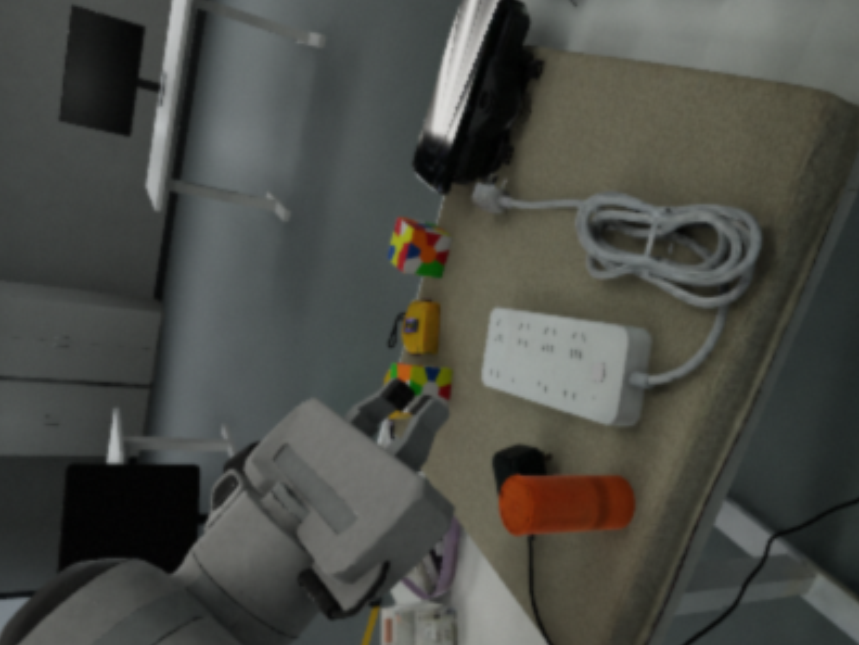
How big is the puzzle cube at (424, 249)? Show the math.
Real span ≈ 7.3 cm
Opposite edges: (391, 241), (447, 256)
Span in the image = √((447 − 391)² + (256 − 241)²) = 58 px
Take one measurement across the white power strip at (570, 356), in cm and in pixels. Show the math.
Real span ≈ 8.1 cm
Opposite edges: (563, 410), (576, 319)
Span in the image = √((576 − 563)² + (410 − 319)²) = 92 px
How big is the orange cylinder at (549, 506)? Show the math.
Real span ≈ 11.4 cm
Opposite edges: (498, 506), (635, 506)
Span in the image = 635 − 498 = 137 px
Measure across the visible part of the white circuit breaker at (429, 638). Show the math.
Real span ≈ 9.1 cm
Opposite edges: (381, 638), (457, 638)
Span in the image = 457 − 381 = 76 px
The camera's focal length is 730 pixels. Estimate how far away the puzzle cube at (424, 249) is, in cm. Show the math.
Depth = focal length × real span / span in the image = 730 × 7.3 / 58 = 91.9 cm
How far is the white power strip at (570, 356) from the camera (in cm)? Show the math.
Depth = focal length × real span / span in the image = 730 × 8.1 / 92 = 64.3 cm
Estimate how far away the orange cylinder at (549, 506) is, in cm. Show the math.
Depth = focal length × real span / span in the image = 730 × 11.4 / 137 = 60.7 cm
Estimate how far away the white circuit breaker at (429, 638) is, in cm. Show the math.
Depth = focal length × real span / span in the image = 730 × 9.1 / 76 = 87.4 cm
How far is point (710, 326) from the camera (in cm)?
55.3
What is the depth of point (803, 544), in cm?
135.5
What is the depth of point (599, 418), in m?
0.609
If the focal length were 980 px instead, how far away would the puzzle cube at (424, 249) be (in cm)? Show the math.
Depth = focal length × real span / span in the image = 980 × 7.3 / 58 = 123.3 cm
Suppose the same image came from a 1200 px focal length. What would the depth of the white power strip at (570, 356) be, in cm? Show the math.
Depth = focal length × real span / span in the image = 1200 × 8.1 / 92 = 105.7 cm
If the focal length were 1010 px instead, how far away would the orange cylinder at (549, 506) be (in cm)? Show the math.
Depth = focal length × real span / span in the image = 1010 × 11.4 / 137 = 84.0 cm
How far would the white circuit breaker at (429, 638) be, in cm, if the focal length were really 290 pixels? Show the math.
Depth = focal length × real span / span in the image = 290 × 9.1 / 76 = 34.7 cm
